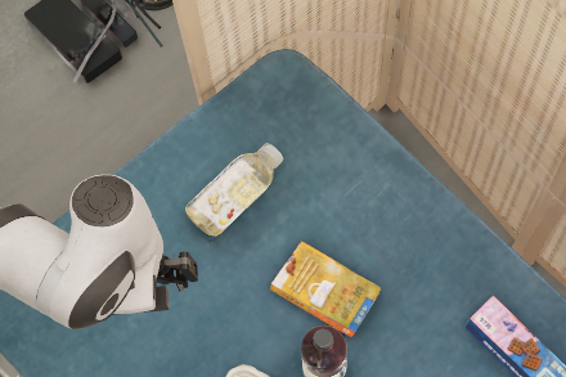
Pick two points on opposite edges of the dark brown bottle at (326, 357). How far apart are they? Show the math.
Real size ≈ 6.3 cm
Edges: (302, 357), (346, 357)
Apparent size = 346 - 302 = 44 px
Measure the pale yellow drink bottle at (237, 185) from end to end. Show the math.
Real size ≈ 15.8 cm
Edges: (196, 225), (268, 157)
Apparent size = √((268 - 196)² + (225 - 157)²) = 99 px
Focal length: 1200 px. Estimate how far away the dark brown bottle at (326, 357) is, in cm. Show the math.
Distance from the camera = focal length · real size / apparent size = 1200 · 6.3 / 44 = 171.8 cm
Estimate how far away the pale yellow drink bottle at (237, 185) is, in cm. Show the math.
Distance from the camera = focal length · real size / apparent size = 1200 · 15.8 / 99 = 191.5 cm
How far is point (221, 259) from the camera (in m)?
1.926
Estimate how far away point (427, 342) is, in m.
1.900
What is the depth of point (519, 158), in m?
2.419
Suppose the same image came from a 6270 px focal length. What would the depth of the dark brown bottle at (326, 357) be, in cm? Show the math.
Distance from the camera = focal length · real size / apparent size = 6270 · 6.3 / 44 = 897.8 cm
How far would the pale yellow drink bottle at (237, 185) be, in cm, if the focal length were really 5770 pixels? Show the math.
Distance from the camera = focal length · real size / apparent size = 5770 · 15.8 / 99 = 920.9 cm
